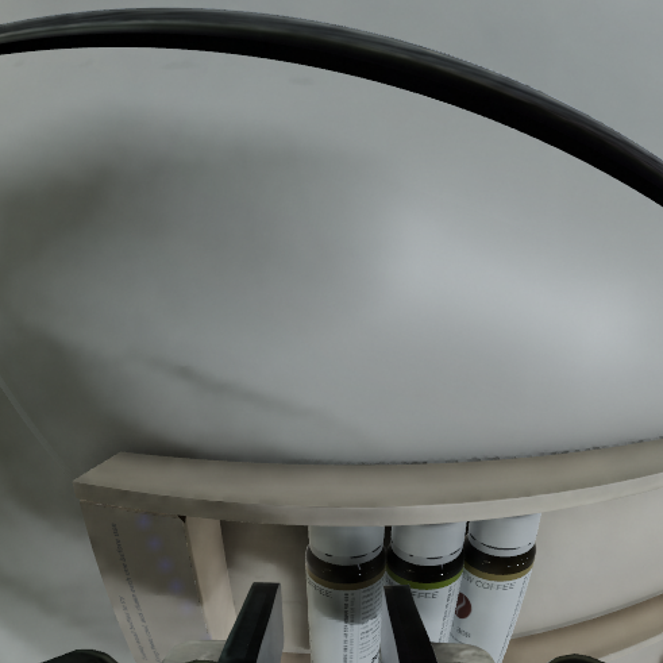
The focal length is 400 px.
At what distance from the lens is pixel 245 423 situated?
0.12 m

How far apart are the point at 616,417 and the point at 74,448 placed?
0.19m

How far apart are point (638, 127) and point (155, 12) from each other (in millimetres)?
184

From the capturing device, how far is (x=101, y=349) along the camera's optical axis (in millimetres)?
118

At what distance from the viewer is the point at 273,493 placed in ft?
0.32

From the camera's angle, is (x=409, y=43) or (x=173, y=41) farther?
(x=173, y=41)

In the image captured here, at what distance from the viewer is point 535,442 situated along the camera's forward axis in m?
0.12

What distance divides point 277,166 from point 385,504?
9.7 cm

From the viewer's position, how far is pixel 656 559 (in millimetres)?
119

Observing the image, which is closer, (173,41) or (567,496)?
(567,496)

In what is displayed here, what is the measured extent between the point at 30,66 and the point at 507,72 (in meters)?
0.18

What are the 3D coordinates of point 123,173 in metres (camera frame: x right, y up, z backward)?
(-0.068, 0.051, -0.113)

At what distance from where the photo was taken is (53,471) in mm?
124

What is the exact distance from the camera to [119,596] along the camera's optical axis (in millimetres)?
97

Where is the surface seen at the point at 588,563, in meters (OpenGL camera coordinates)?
(0.102, -0.093, -0.119)

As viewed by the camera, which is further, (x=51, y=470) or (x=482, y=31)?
(x=51, y=470)

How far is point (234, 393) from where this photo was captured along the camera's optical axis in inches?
4.64
